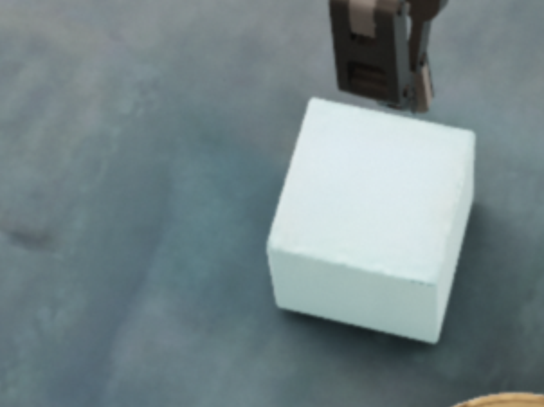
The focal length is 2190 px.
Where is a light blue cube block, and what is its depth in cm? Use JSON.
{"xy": [368, 249], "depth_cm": 88.7}
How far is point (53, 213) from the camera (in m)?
0.976
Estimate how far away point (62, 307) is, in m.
0.955
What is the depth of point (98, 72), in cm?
100.9
